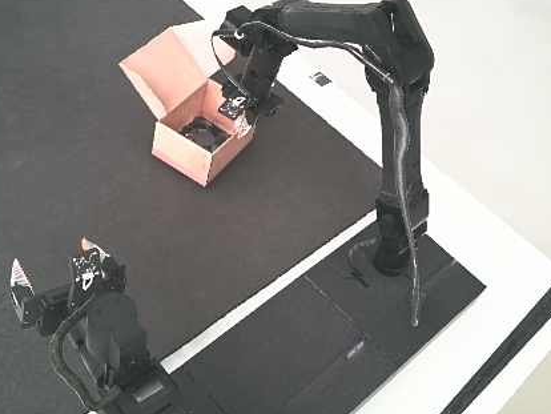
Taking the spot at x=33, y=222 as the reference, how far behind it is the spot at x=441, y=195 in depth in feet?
Around 0.9 feet
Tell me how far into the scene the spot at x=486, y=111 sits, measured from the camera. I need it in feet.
Around 9.9 feet
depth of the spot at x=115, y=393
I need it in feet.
Around 2.8 feet
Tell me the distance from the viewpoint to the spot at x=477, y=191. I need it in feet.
Around 8.8 feet
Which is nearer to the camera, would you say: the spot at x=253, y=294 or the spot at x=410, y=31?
The spot at x=410, y=31
